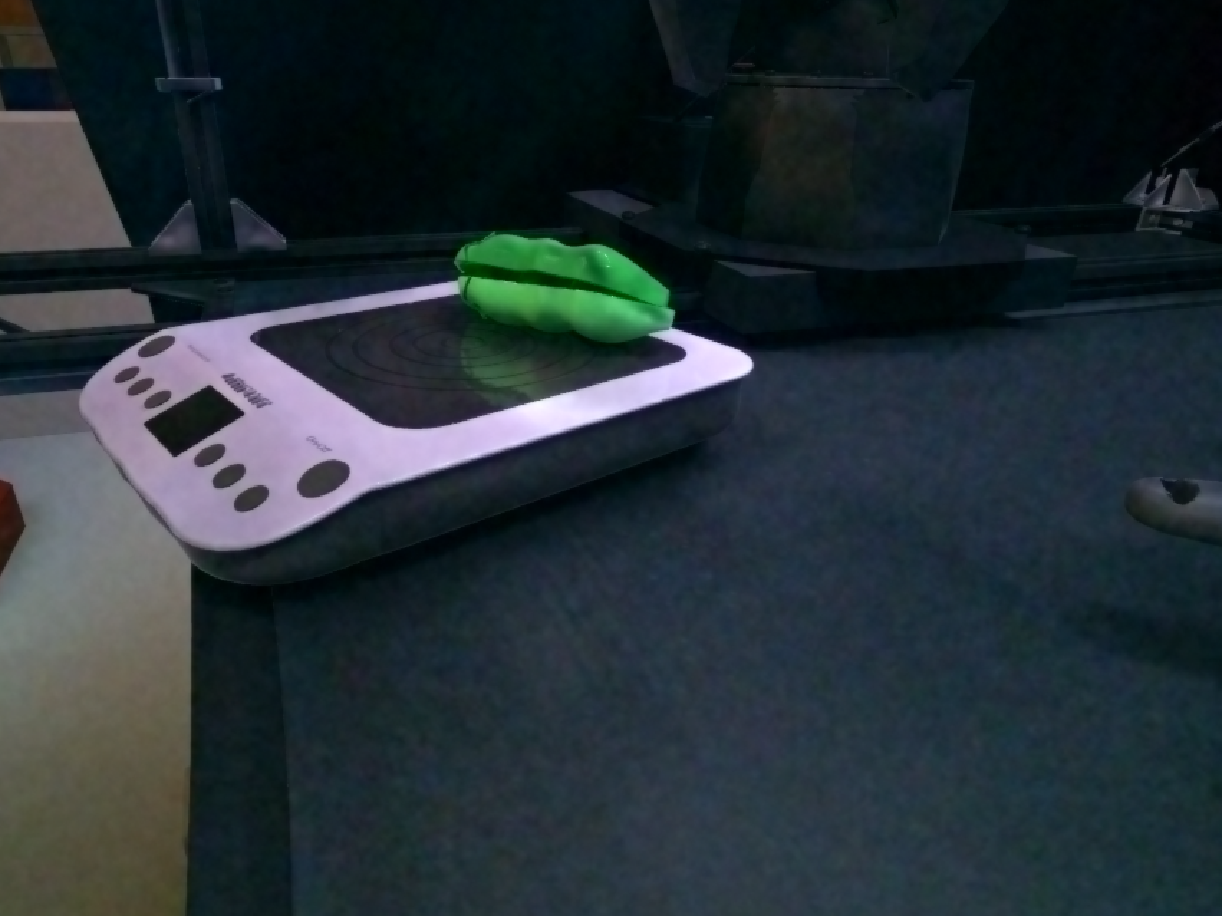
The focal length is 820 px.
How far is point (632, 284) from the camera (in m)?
0.261
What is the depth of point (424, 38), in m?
0.484
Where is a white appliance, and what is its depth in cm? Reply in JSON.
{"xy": [262, 485], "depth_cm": 19.6}
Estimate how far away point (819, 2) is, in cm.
39.6
